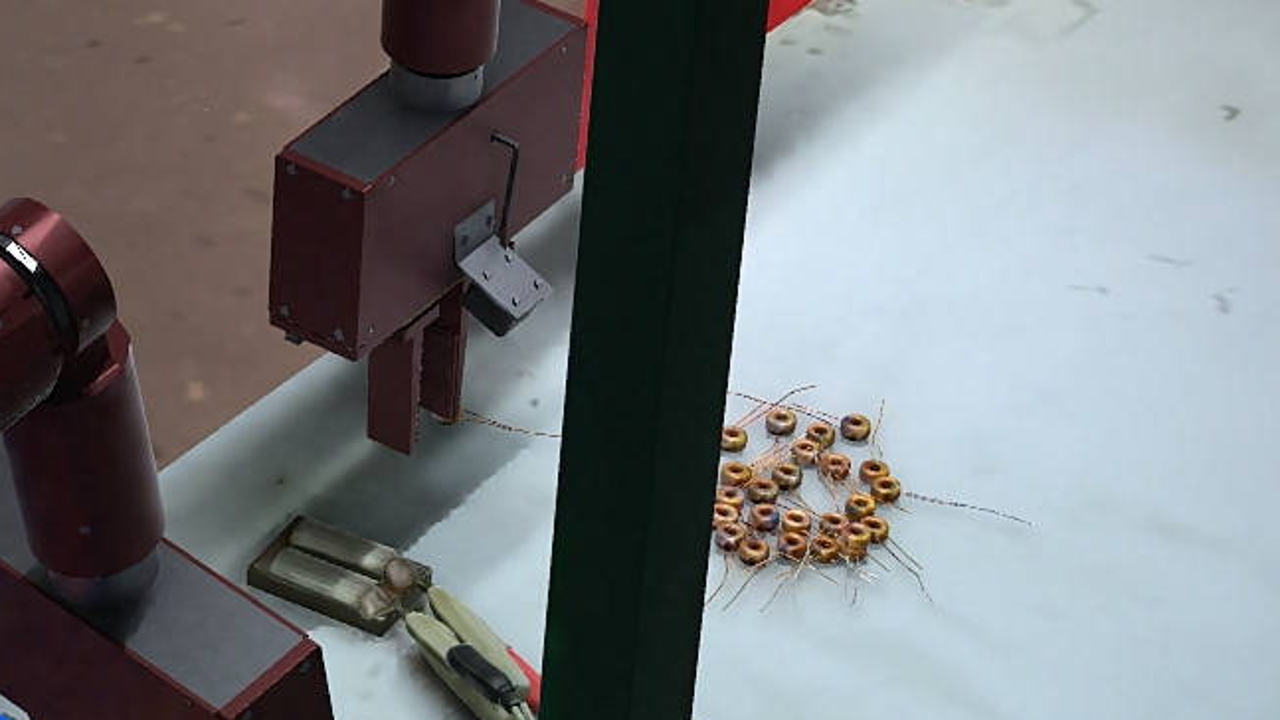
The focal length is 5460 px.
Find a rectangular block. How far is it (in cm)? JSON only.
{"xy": [353, 580], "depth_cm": 225.6}
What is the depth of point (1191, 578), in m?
2.316
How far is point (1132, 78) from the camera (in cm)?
262.0
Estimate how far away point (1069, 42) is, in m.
2.642
